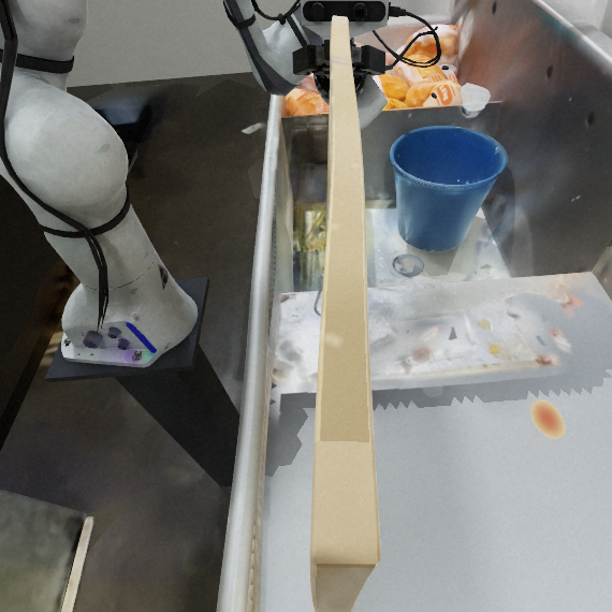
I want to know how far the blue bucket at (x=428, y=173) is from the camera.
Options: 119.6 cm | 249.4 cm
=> 119.6 cm
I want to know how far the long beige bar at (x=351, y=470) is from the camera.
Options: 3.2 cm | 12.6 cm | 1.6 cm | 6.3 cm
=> 12.6 cm
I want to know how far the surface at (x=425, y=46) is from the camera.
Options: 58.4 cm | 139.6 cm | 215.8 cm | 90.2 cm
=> 139.6 cm
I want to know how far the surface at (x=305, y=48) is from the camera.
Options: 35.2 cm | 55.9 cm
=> 55.9 cm
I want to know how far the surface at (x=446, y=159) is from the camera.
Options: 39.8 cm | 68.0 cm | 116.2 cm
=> 116.2 cm
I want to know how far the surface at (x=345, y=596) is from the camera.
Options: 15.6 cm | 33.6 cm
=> 15.6 cm
